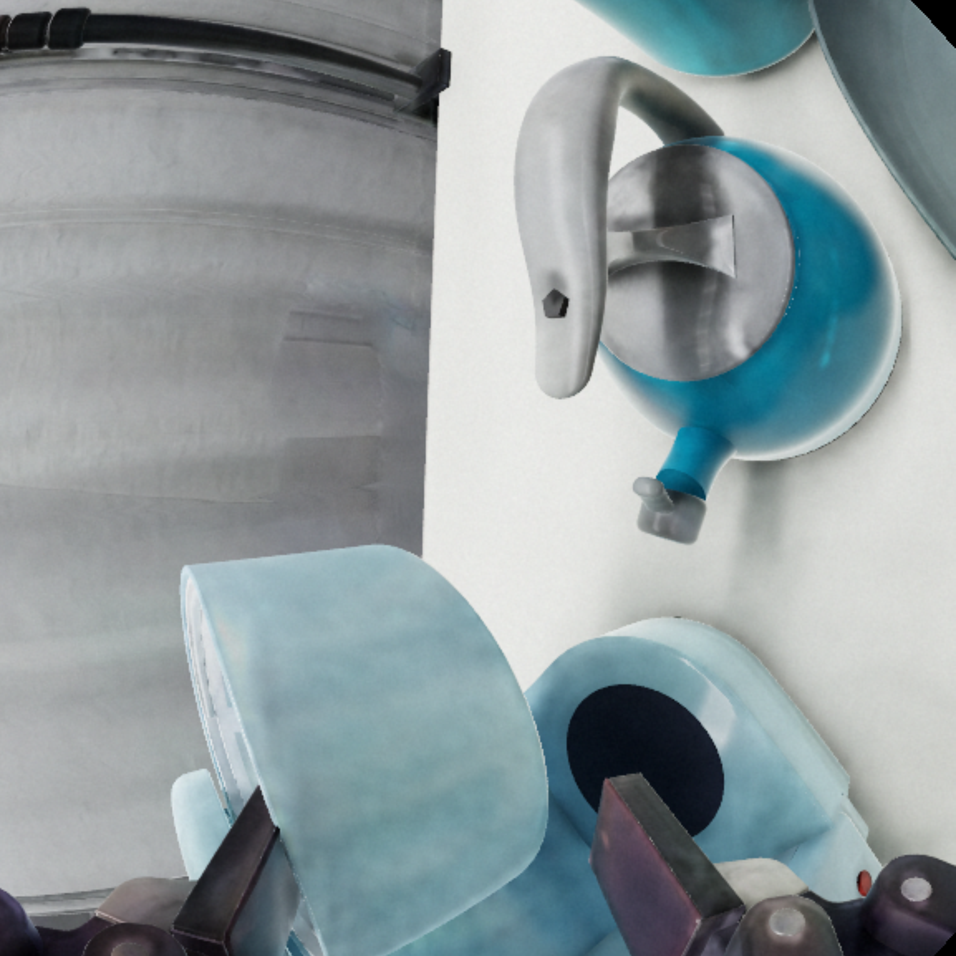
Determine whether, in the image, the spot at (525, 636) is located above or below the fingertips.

above

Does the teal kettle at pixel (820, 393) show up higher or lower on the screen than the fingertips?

higher

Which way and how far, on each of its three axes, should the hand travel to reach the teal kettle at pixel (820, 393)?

right 105 millimetres / up 88 millimetres / forward 25 millimetres

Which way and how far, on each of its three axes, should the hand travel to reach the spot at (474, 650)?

right 5 millimetres / up 29 millimetres / forward 19 millimetres

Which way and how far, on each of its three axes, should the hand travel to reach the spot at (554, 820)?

right 60 millimetres / down 104 millimetres / forward 125 millimetres

